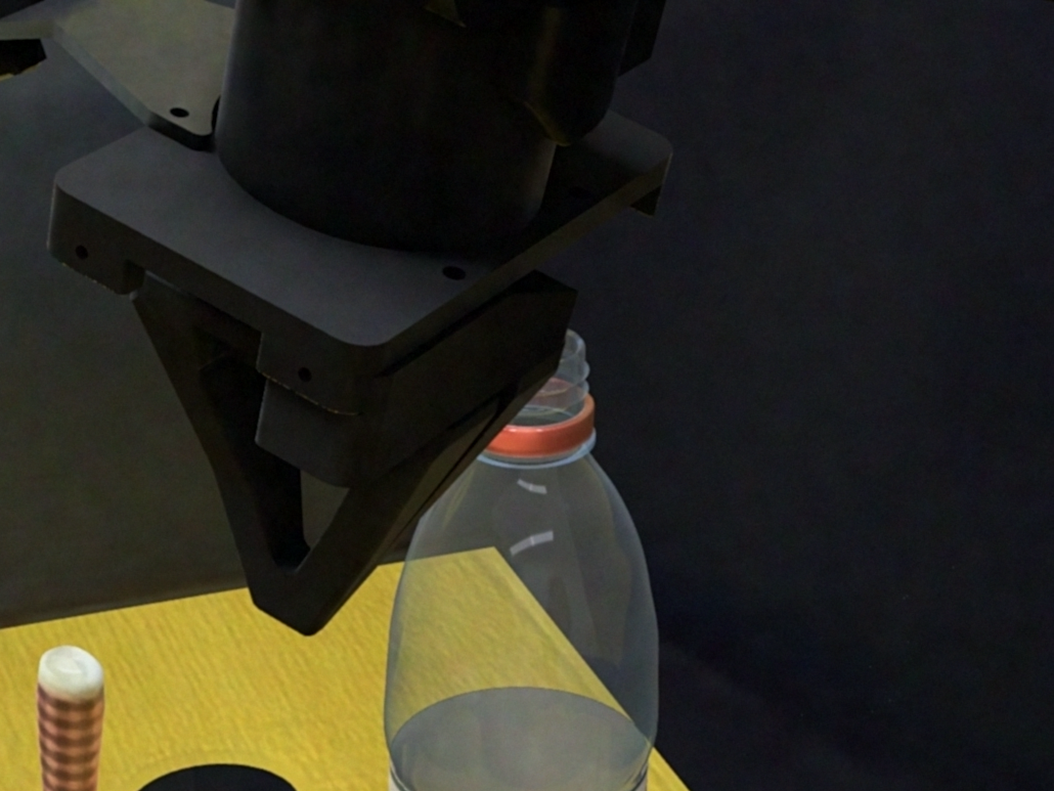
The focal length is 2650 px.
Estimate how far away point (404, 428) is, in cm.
43.0
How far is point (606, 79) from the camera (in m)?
0.423
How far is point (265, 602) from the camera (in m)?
0.511
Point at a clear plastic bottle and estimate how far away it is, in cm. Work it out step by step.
Pixel: (561, 696)
Edges: (389, 769), (647, 773)
Size in the image = √((647 − 389)² + (773 − 769)²) = 258 px
Actual size ≈ 6.1 cm
Distance from the camera = focal length × actual size ÷ size in the image = 2650 × 6.1 ÷ 258 = 62.7 cm
